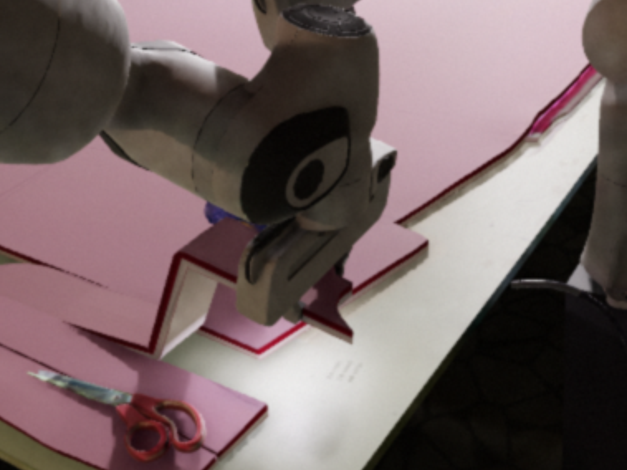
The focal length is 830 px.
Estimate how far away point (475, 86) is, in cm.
153.9
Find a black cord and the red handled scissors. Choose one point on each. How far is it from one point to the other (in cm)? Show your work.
Black cord: at (566, 287), depth ~ 82.2 cm
Red handled scissors: at (138, 409), depth ~ 88.9 cm
Offset in the image plane ~ 46.4 cm
Depth offset = 88.9 - 82.2 = 6.7 cm
Straight-line distance = sqrt(offset in the image plane**2 + depth offset**2) = sqrt(46.4**2 + 6.7**2) = 46.9 cm
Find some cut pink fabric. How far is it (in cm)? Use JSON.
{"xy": [156, 338], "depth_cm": 94.6}
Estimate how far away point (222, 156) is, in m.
0.567
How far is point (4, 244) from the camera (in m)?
1.246
